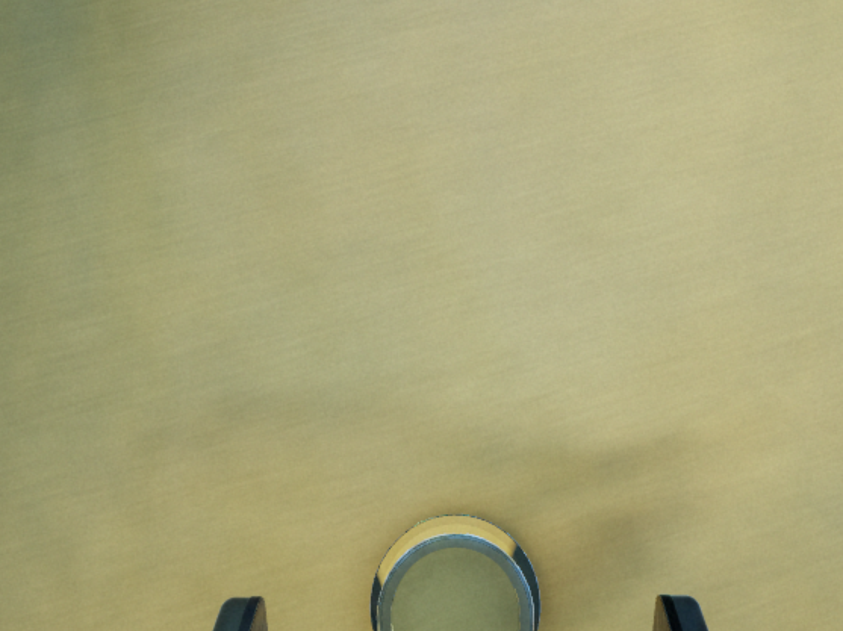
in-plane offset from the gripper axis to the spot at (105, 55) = left by 13 cm, up by 7 cm
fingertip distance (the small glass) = 7 cm
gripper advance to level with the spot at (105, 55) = 19 cm
